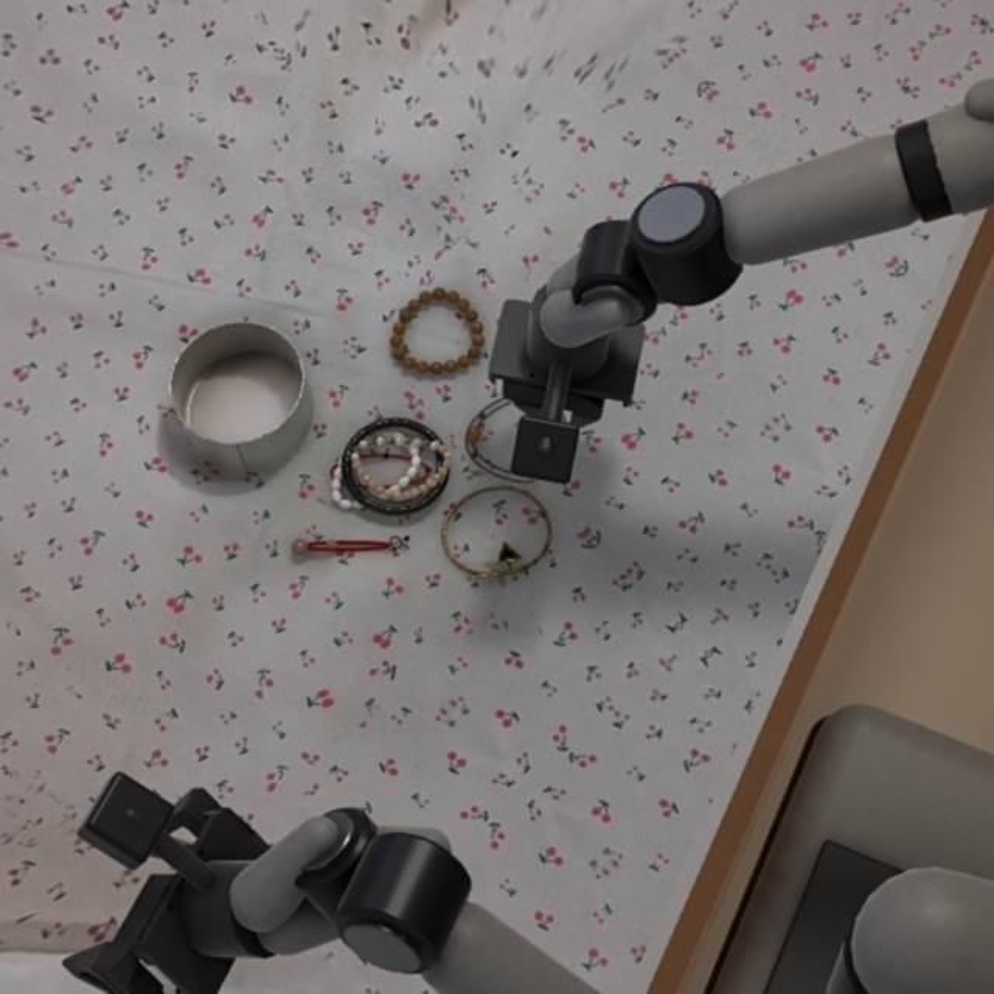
[request] What's the distance to the red cord bracelet at 300,547 from the camera position?
A: 3.3 m
B: 5.4 m
C: 9.0 m
D: 2.0 m
[reply] D
[request] Grasp planning: width of the metal tin? A rough figure will do.
[reply] 0.1 m
[request] Does the amber bead bracelet at 399,326 measure less than 0.09 m from side to side?
A: No
B: Yes
[reply] B
